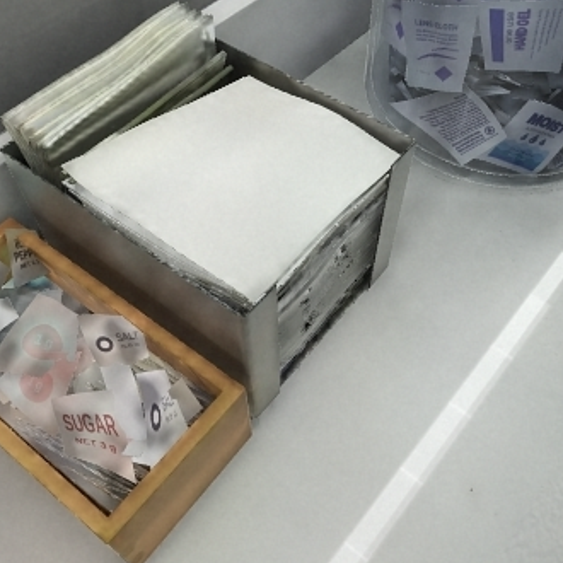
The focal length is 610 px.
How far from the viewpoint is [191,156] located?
317mm

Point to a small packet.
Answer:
(26,389)

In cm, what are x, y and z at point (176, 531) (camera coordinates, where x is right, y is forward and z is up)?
(-5.4, 31.4, -12.9)

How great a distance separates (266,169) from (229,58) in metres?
0.100

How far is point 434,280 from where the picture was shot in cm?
40.1

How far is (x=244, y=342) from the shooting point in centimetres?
27.4

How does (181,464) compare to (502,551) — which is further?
(502,551)

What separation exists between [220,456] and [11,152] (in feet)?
0.629

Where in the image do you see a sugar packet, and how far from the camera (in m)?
[104,442], 0.283 m

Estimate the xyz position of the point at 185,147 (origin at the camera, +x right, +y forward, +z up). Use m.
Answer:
(-0.050, 0.321, 0.070)

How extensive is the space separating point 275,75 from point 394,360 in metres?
0.182

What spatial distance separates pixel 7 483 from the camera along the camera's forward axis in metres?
0.330

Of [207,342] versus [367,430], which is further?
[367,430]

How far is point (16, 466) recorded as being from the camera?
13.19 inches

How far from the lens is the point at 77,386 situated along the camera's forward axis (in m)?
0.307

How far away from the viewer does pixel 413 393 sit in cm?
35.5

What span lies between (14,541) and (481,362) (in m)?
0.276

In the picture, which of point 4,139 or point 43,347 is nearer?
point 43,347

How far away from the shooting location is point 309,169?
31.2cm

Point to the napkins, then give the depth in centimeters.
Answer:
[96,113], 32.0 centimeters
